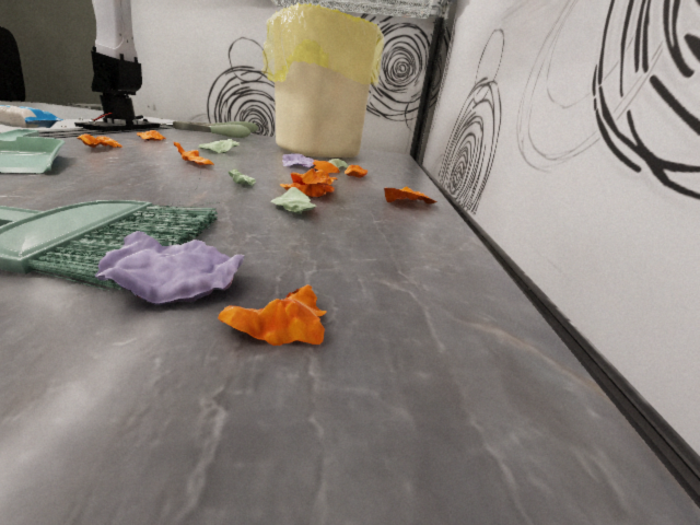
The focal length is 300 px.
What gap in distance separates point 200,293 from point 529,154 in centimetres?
38.2

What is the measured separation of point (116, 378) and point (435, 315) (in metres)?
0.17

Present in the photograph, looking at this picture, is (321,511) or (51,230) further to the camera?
(51,230)

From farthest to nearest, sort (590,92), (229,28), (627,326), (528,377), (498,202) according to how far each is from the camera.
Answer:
1. (229,28)
2. (498,202)
3. (590,92)
4. (627,326)
5. (528,377)

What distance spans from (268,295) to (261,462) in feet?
0.33

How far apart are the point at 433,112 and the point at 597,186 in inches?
33.09

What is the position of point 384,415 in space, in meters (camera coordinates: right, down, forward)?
(0.014, 0.064, 0.123)

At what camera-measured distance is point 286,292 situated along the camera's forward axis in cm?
19.3

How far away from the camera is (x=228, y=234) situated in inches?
10.30

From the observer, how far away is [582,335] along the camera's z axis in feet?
0.72

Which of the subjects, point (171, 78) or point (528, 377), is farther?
point (171, 78)

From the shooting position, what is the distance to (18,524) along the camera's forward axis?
0.08 metres

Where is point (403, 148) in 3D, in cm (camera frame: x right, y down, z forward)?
(18.3, -39.3, 101.9)

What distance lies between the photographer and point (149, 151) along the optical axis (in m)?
0.54

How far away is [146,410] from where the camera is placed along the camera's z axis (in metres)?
0.11

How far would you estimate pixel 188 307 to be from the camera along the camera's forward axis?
16.9 centimetres

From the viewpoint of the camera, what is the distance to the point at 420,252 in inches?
10.91

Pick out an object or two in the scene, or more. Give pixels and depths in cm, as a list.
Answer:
- container (300,28): 55.1 cm
- green dustpan (16,146): 40.9 cm
